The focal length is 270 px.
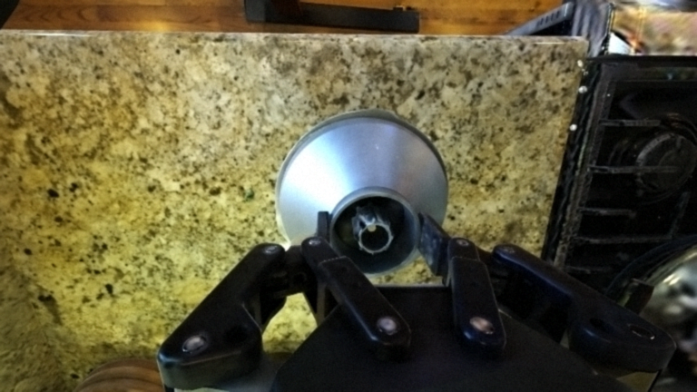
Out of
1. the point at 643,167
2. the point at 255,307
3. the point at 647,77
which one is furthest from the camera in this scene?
the point at 643,167

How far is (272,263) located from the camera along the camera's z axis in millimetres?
104

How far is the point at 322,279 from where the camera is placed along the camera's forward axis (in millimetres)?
96

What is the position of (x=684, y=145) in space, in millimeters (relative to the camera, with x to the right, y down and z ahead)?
(462, -69, 371)

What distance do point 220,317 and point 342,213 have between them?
113 mm

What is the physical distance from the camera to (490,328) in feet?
0.23

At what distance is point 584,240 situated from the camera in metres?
0.38

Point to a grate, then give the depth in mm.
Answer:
[608,72], 318 mm

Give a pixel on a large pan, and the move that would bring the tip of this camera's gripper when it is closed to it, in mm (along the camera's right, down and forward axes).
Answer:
(630, 294), offset (278, 84, 108)

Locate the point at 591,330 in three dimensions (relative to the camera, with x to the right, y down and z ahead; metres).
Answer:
(0.070, 0.039, 0.077)

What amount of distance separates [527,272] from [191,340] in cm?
11.9

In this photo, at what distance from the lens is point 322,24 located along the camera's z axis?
101.7 cm

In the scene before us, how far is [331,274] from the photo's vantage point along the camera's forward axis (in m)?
0.09

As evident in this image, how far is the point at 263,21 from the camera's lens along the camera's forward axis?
1006mm

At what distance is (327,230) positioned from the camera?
13.4 cm

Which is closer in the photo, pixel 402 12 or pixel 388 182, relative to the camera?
pixel 388 182

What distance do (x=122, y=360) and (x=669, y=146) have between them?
85.2 cm

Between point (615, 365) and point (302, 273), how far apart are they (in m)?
0.10

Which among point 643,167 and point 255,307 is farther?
point 643,167
